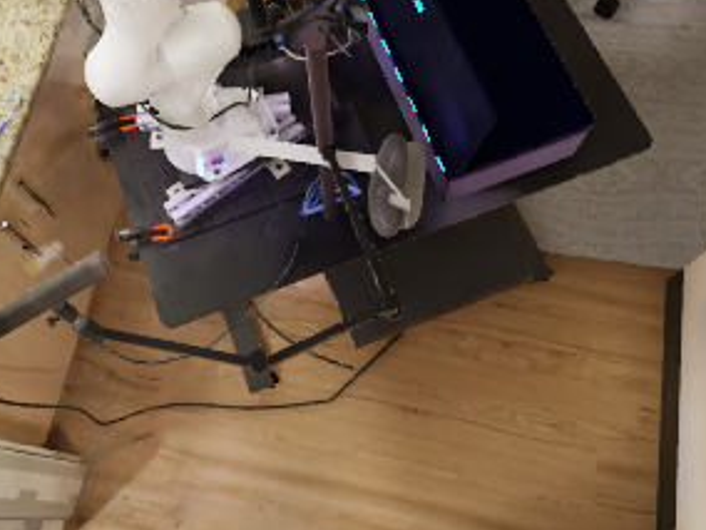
> How far does the box at pixel (x=545, y=153) lie from the point of view of this shot, in centimetres? Round it.
156 centimeters
> For this image, determine the depth of the laptop at pixel (x=508, y=83). (in centimetres) Round it.
153 centimeters
> Is the spot at (x=118, y=451) in excess of 500 centimeters from the lens?
nope
